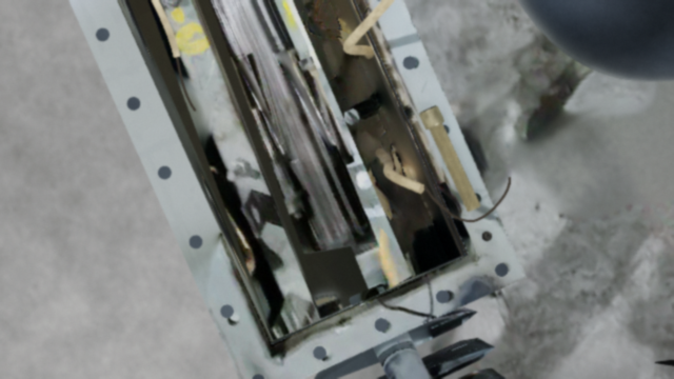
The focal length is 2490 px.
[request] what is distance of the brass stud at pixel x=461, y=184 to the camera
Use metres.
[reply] 2.66 m
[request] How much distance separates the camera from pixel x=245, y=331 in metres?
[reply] 2.68 m
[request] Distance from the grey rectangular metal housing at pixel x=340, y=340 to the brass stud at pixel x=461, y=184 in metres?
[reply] 0.21 m
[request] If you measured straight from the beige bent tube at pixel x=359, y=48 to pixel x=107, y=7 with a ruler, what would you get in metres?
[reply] 0.28 m
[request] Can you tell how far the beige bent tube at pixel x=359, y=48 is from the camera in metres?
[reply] 2.71 m
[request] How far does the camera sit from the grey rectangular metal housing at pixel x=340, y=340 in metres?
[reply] 2.68 m
